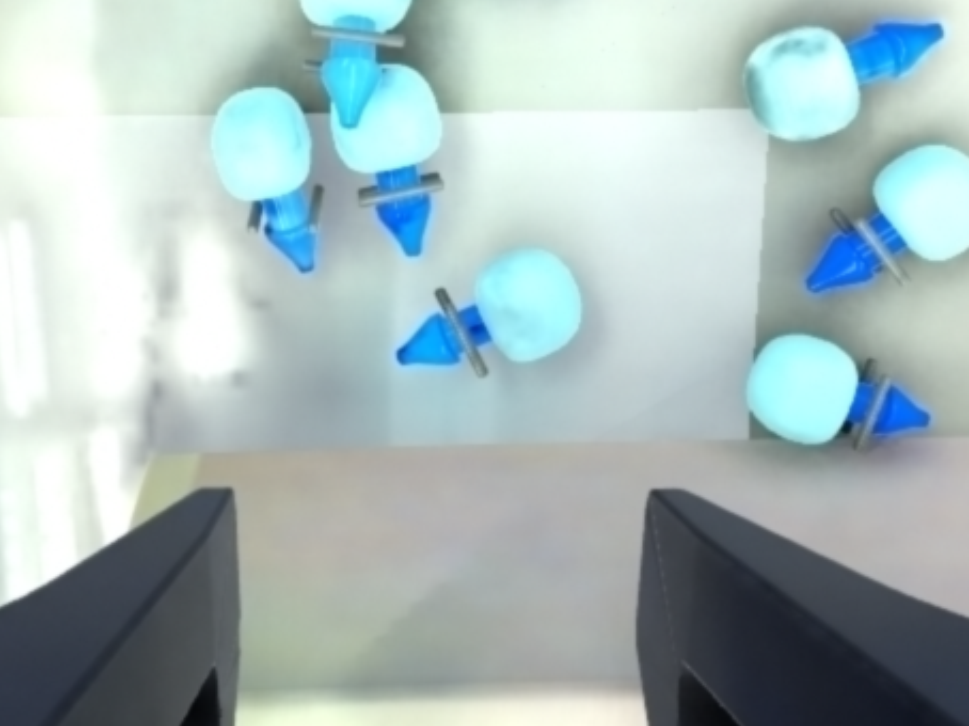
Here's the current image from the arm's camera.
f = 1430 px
To be in line with pixel [568, 577], the fingertips should slide 15 millimetres right.
Compared with the fingertips, pixel [316, 451] sits off to the side by 12 millimetres left.
The forward distance from the fingertips along the gripper's axis to pixel [568, 577] is 31 millimetres.
The forward distance from the fingertips along the gripper's axis to pixel [316, 451] is 66 millimetres.
